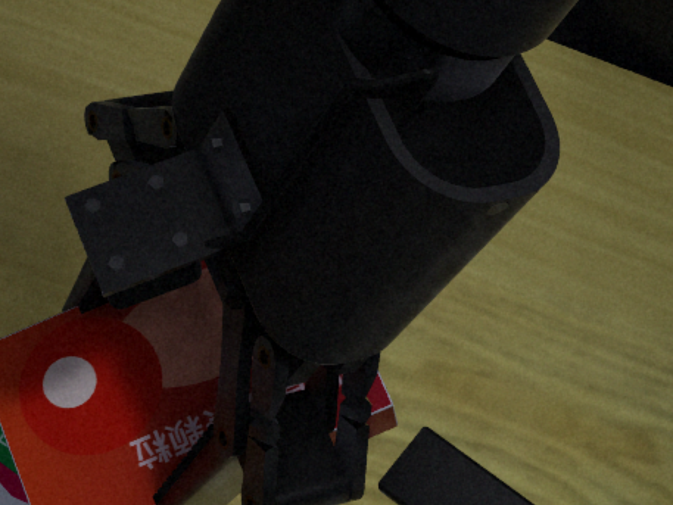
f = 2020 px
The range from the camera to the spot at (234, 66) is 46.9 cm.
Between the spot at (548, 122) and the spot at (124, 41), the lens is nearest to the spot at (548, 122).
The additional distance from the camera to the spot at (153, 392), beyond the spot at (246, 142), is 11.1 cm.
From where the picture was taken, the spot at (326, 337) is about 47.1 cm away.
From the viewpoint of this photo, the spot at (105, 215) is 47.7 cm away.
